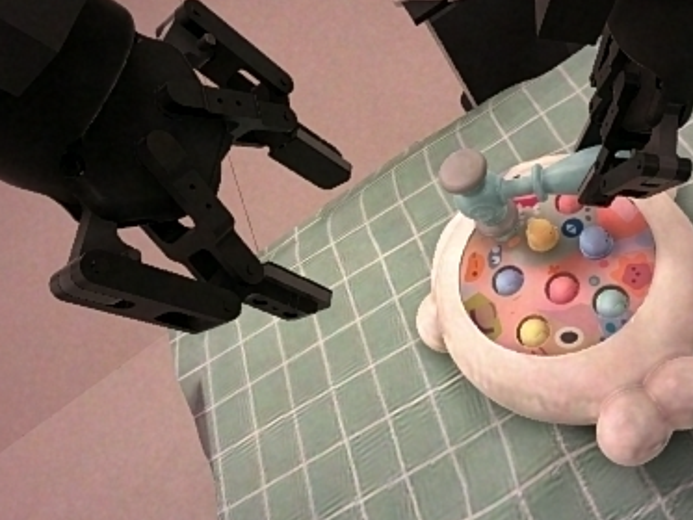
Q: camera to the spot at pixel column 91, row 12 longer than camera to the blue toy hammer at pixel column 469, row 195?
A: no
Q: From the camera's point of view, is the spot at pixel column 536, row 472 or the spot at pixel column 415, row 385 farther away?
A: spot at pixel column 415, row 385
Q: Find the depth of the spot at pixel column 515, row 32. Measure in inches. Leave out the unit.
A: 29.0
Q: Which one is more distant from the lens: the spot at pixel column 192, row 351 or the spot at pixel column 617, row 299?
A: spot at pixel column 192, row 351
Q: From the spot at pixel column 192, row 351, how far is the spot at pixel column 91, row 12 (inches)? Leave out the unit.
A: 18.5
